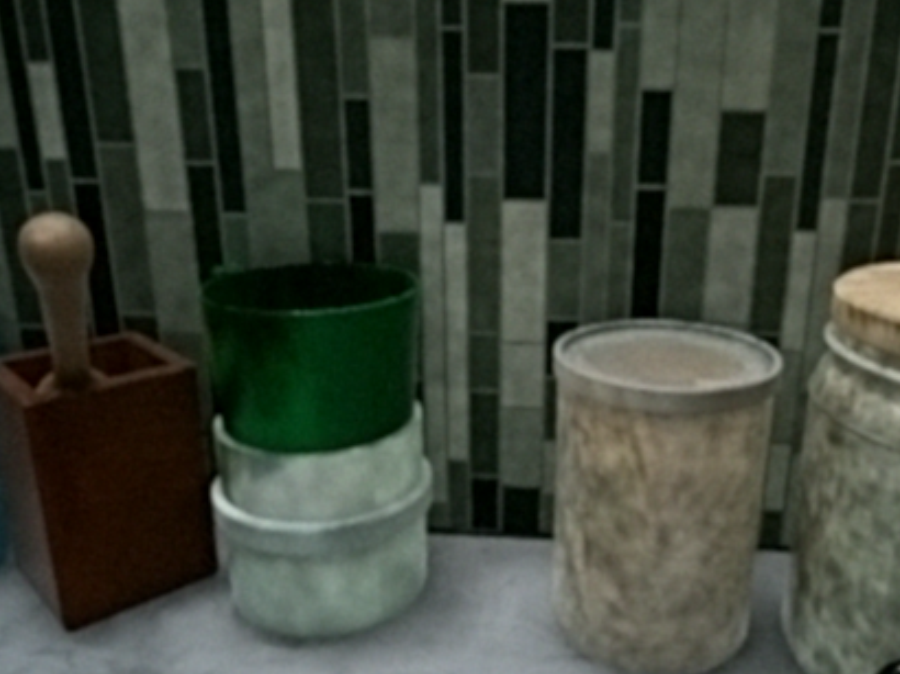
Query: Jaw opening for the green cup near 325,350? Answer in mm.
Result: 98 mm
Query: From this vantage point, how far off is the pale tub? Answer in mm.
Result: 416 mm
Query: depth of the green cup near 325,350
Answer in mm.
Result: 382 mm
